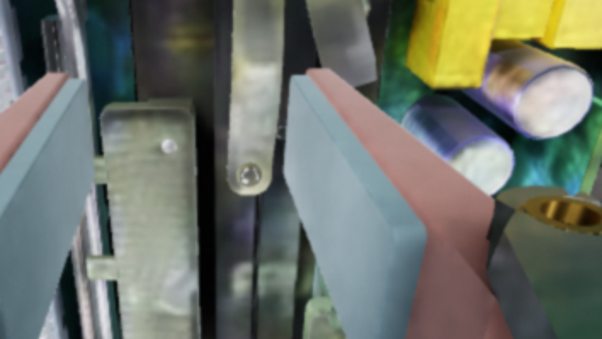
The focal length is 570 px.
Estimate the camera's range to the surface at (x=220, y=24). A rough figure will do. 16 cm
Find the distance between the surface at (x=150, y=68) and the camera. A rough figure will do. 17 cm
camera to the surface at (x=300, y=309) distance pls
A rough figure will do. 21 cm
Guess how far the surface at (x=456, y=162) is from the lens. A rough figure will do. 15 cm
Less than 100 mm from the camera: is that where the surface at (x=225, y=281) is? No
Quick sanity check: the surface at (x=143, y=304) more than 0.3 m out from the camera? No
